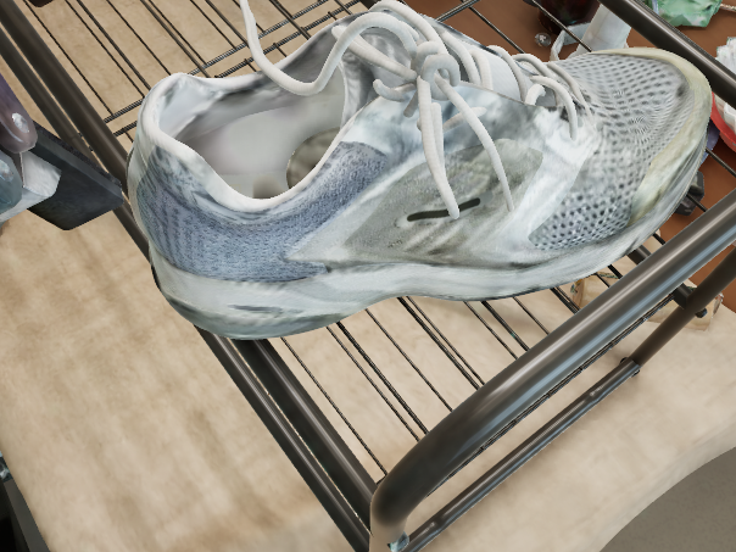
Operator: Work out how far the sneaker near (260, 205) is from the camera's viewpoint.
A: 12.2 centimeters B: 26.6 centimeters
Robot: B
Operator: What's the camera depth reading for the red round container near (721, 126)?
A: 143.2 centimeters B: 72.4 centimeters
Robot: B
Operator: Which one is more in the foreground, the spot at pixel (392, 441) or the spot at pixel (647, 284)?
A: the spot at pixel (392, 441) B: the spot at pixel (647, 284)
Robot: B
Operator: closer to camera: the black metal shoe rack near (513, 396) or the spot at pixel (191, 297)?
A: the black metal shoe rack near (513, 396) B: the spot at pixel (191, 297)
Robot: A
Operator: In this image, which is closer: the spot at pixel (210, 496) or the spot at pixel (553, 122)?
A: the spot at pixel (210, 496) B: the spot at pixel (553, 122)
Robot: B
